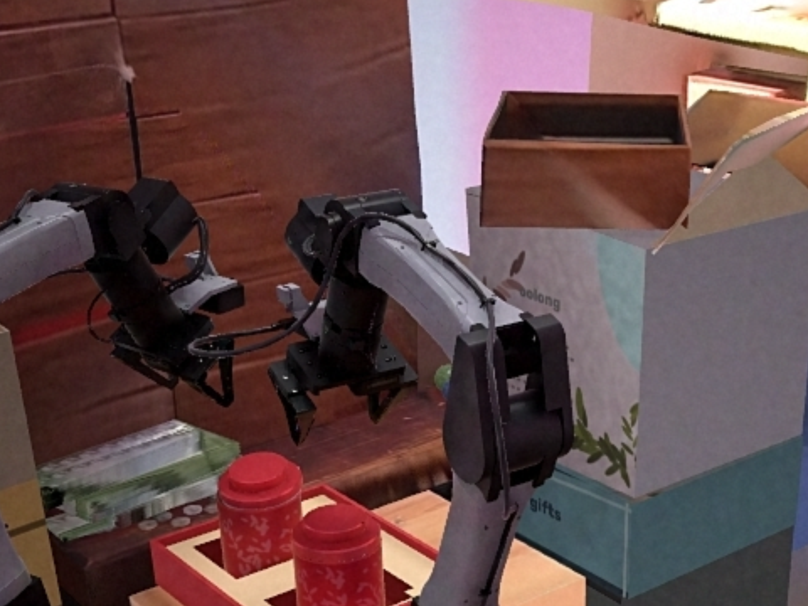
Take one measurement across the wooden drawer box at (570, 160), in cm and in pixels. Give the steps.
Real size ≈ 24.6 cm
Opposite edges: (481, 158), (691, 163)
Apparent size = √((691 - 481)² + (163 - 158)²) = 210 px
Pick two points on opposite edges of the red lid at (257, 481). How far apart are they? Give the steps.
Real size ≈ 9.9 cm
Opposite edges: (217, 481), (303, 481)
Apparent size = 303 - 217 = 86 px
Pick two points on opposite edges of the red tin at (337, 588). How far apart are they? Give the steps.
Real size ≈ 9.4 cm
Opposite edges: (296, 595), (383, 582)
Apparent size = √((383 - 296)² + (595 - 582)²) = 88 px
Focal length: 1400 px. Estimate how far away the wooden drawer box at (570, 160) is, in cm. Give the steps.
Distance from the camera = focal length × real size / apparent size = 1400 × 24.6 / 210 = 164.0 cm
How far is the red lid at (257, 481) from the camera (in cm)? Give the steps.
Distance from the camera = focal length × real size / apparent size = 1400 × 9.9 / 86 = 161.2 cm
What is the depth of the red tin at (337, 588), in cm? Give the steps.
Distance from the camera = focal length × real size / apparent size = 1400 × 9.4 / 88 = 149.5 cm
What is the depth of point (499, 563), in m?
1.232
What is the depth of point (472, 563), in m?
1.227
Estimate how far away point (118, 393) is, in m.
1.810
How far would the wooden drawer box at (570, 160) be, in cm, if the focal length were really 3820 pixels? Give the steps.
Distance from the camera = focal length × real size / apparent size = 3820 × 24.6 / 210 = 447.5 cm
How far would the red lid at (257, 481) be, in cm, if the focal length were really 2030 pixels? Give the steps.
Distance from the camera = focal length × real size / apparent size = 2030 × 9.9 / 86 = 233.7 cm
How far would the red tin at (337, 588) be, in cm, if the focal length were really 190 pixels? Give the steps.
Distance from the camera = focal length × real size / apparent size = 190 × 9.4 / 88 = 20.3 cm
